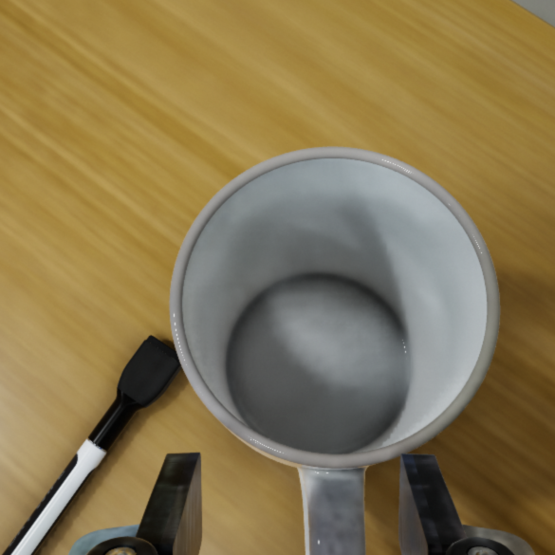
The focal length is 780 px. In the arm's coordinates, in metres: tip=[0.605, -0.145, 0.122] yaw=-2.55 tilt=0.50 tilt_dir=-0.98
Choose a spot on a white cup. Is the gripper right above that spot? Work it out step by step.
White cup: pixel (343, 286)
Going straight down, the gripper lands at: (298, 489)
Offset right in the image ~ 0.019 m
Offset up in the image ~ 0.082 m
Image right, in the arm's axes = (cos(yaw), sin(yaw)) = (cos(-2.55), sin(-2.55)) = (-0.830, -0.558)
Image up, in the arm's axes = (-sin(yaw), cos(yaw)) = (0.558, -0.830)
Move = offset right * image right + offset up * image up = 0.019 * (-0.830, -0.558) + 0.082 * (0.558, -0.830) = (0.030, -0.079) m
New position = tip + move = (0.605, -0.145) + (0.030, -0.079) = (0.635, -0.224) m
Distance to move = sqrt(0.030**2 + (-0.079)**2) = 0.085 m
Lined up (within 0.02 m)? 0.085 >= 0.02, so no
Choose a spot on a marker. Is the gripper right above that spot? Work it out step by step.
Marker: pixel (30, 540)
Going straight down, the gripper lands at: (298, 489)
Offset right in the image ~ -0.101 m
Offset up in the image ~ -0.018 m
Image right, in the arm's axes = (cos(yaw), sin(yaw)) = (cos(-2.55), sin(-2.55)) = (-0.830, -0.558)
Image up, in the arm's axes = (-sin(yaw), cos(yaw)) = (0.558, -0.830)
Move = offset right * image right + offset up * image up = -0.101 * (-0.830, -0.558) + (-0.018) * (0.558, -0.830) = (0.074, 0.071) m
New position = tip + move = (0.605, -0.145) + (0.074, 0.071) = (0.679, -0.074) m
Distance to move = sqrt(0.074**2 + 0.071**2) = 0.103 m
Lined up (within 0.02 m)? 0.103 >= 0.02, so no
